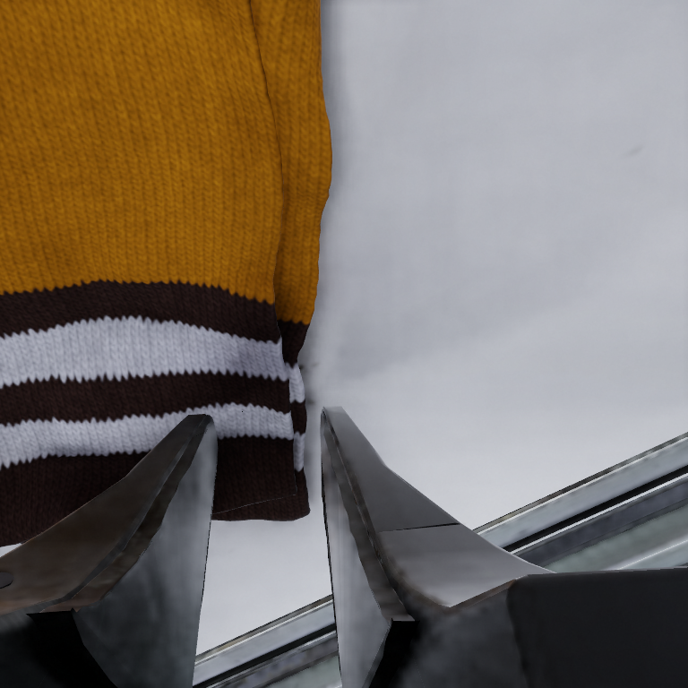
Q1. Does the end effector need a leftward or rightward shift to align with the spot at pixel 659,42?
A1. Right.

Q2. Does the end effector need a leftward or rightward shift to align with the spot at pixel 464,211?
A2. Right.

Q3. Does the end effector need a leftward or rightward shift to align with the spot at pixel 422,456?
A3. Right.

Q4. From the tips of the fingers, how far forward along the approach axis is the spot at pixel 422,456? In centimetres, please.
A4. 0.6 cm.

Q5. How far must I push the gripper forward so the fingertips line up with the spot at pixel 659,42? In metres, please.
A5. 0.034 m.

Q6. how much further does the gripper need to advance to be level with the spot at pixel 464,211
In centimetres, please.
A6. 2.5 cm.

